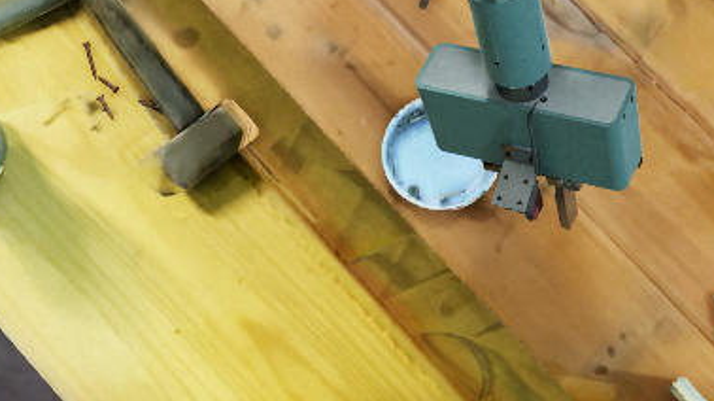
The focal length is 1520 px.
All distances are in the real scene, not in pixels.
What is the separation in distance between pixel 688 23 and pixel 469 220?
0.799ft

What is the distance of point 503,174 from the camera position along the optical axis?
1100 millimetres

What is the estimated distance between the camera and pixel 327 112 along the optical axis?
128.5 cm

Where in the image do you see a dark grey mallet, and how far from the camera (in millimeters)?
[227, 133], 1397 millimeters

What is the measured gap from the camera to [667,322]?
3.997ft

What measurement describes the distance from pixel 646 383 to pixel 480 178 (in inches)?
8.32

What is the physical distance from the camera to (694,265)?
122.2 centimetres

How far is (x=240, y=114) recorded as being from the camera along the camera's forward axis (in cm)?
140.0

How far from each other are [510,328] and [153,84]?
426 mm

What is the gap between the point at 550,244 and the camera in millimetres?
1241

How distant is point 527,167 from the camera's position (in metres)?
1.094

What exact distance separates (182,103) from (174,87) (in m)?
0.017

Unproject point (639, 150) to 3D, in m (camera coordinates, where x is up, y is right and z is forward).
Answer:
(0.036, 0.201, 1.081)

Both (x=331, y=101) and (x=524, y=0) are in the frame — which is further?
(x=331, y=101)

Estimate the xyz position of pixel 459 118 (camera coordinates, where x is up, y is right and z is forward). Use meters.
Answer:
(0.059, 0.074, 1.091)

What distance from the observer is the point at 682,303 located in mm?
1219

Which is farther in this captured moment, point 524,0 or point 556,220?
point 556,220
